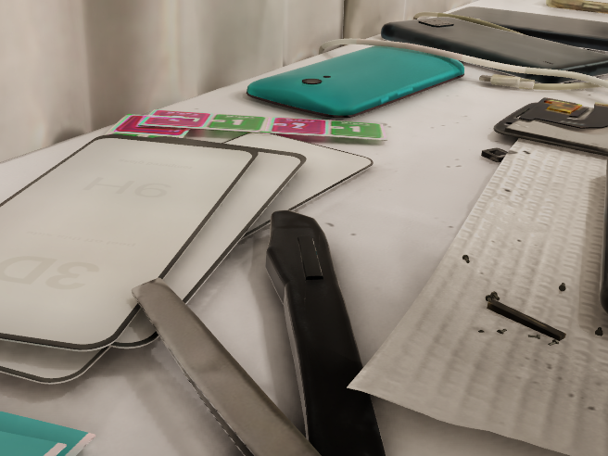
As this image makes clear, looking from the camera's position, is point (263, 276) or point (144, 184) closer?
point (263, 276)

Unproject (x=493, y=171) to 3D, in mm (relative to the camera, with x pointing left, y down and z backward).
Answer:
(-82, -24, -325)

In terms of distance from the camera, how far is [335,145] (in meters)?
0.348

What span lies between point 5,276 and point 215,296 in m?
0.059

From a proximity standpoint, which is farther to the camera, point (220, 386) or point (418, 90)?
point (418, 90)

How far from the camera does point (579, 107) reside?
39.4cm

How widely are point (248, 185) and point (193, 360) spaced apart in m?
0.120

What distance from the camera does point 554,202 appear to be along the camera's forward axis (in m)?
0.289

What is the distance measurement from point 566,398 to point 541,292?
60 millimetres

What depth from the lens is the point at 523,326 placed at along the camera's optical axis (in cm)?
20.3

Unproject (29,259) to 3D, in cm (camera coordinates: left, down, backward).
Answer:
(8.0, 0.9, -21.5)

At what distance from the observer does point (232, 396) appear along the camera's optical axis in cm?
15.8

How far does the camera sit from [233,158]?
0.299 metres

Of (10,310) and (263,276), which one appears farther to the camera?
(263,276)

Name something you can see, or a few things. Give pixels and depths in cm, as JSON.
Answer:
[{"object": "teal phone", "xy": [363, 74], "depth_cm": 42.8}]

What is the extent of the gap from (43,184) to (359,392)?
0.154m

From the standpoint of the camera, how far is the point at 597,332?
201mm

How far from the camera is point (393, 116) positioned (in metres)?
0.395
